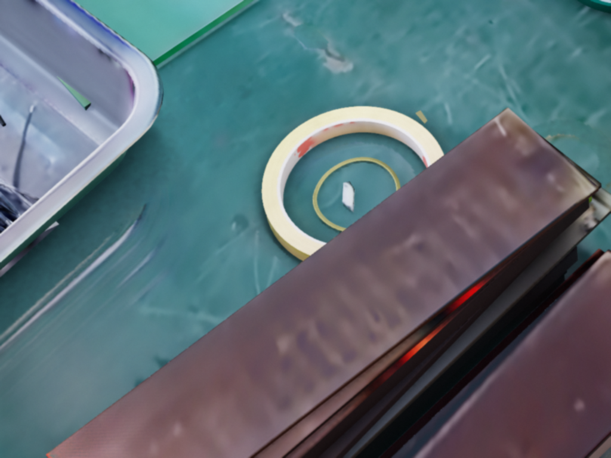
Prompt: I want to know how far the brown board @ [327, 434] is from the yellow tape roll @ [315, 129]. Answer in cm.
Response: Best guess: 22.5 cm.

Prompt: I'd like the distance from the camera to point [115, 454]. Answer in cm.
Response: Roughly 98.9 cm.

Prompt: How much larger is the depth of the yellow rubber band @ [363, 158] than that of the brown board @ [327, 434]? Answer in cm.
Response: Something like 17.1 cm.

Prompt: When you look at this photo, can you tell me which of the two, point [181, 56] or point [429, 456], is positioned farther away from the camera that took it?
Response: Point [181, 56] is the farther one.

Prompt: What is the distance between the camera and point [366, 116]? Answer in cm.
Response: It's 116.3 cm away.

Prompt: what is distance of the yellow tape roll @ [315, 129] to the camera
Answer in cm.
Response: It's roughly 116.3 cm from the lens.

